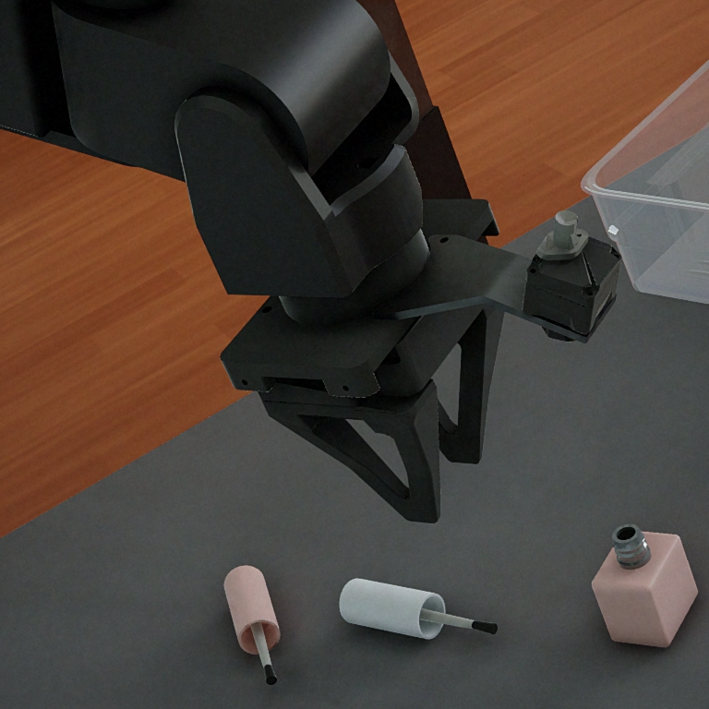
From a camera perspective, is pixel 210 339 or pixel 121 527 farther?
pixel 210 339

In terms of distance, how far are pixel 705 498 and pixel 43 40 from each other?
328 mm

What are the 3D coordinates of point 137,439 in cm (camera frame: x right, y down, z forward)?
(-25.6, 10.1, 249.8)

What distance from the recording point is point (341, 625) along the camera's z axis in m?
0.882

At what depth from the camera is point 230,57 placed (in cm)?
69.5

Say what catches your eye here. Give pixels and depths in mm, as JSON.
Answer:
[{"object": "pink square bottle", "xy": [654, 565], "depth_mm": 797}, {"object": "white brush cap", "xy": [427, 606], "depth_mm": 863}, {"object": "pink brush cap", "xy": [243, 594], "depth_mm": 892}]

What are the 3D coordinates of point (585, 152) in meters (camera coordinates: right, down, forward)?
(0.294, -0.256, 2.696)

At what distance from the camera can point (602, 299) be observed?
711 millimetres

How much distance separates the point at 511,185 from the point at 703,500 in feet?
6.057

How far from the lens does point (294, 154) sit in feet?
2.303

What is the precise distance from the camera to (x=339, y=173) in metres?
0.731

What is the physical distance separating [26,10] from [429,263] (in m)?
0.166

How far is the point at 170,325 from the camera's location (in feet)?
8.849

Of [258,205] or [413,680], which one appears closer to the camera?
[258,205]

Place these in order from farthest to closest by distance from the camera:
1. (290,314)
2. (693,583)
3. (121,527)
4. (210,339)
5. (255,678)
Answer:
(210,339)
(121,527)
(255,678)
(693,583)
(290,314)

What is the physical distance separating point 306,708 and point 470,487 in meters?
0.137

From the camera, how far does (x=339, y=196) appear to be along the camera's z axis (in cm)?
71.7

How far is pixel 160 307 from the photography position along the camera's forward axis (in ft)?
9.005
